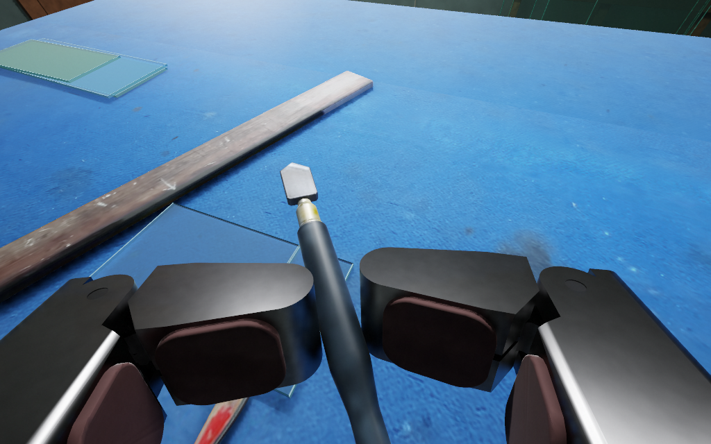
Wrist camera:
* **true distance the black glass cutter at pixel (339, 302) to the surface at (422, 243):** 25.6 cm
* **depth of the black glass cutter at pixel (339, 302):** 10.2 cm
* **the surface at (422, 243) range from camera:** 34.4 cm
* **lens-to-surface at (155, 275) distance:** 9.2 cm
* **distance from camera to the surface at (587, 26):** 76.0 cm
